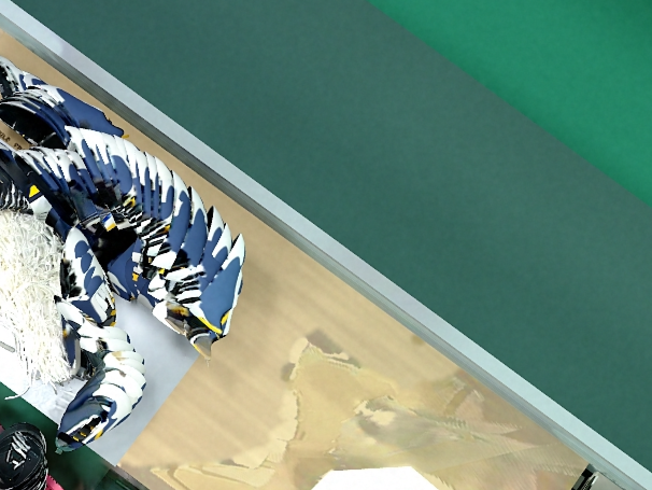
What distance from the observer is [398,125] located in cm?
472.1

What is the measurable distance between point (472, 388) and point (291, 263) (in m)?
0.564

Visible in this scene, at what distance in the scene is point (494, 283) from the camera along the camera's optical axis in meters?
4.664

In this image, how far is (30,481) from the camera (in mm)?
4945

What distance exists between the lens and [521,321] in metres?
4.651

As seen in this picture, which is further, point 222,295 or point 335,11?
point 335,11

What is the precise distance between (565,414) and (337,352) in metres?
0.602

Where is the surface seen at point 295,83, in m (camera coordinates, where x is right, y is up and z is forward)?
(-0.081, 0.428, 4.719)

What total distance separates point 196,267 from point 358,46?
887 mm

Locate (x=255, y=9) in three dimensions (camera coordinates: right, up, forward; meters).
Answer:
(-0.188, 0.628, 4.748)

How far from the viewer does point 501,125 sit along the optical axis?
474.3cm

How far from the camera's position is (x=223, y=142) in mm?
4675

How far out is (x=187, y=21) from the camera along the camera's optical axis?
4.727 meters

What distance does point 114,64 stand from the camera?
469.0 centimetres

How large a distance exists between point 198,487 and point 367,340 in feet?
1.857

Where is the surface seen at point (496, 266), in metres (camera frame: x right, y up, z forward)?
(0.448, -0.056, 4.673)

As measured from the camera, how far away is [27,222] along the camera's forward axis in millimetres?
4518

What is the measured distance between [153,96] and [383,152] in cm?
62.4

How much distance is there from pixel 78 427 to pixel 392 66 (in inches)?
50.19

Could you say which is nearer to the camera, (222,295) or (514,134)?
(222,295)

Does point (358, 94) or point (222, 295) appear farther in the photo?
point (358, 94)
